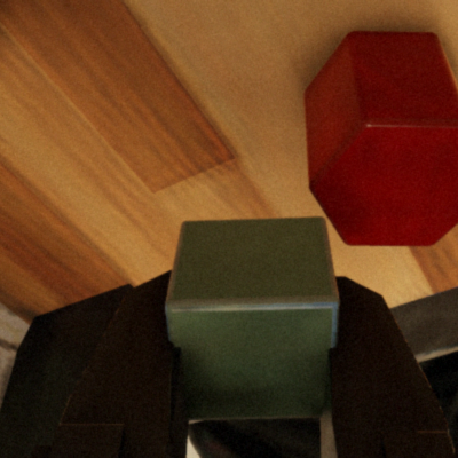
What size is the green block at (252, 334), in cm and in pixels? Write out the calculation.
Physical size ≈ 3.8 cm
Endpoints: (250, 218), (255, 418)
Size in the image = √((255 − 250)² + (418 − 218)²) = 200 px
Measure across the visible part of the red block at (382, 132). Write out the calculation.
Physical size ≈ 5.5 cm
Endpoints: (346, 34), (424, 246)
Size in the image = √((424 − 346)² + (246 − 34)²) = 226 px
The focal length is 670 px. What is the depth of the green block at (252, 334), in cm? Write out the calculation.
Distance from the camera = focal length × physical size ÷ size in the image = 670 × 3.8 ÷ 200 = 12.7 cm
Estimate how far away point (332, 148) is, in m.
0.147
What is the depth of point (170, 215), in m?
0.212
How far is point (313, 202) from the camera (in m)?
0.208
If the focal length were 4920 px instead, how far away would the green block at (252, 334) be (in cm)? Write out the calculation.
Distance from the camera = focal length × physical size ÷ size in the image = 4920 × 3.8 ÷ 200 = 93.5 cm
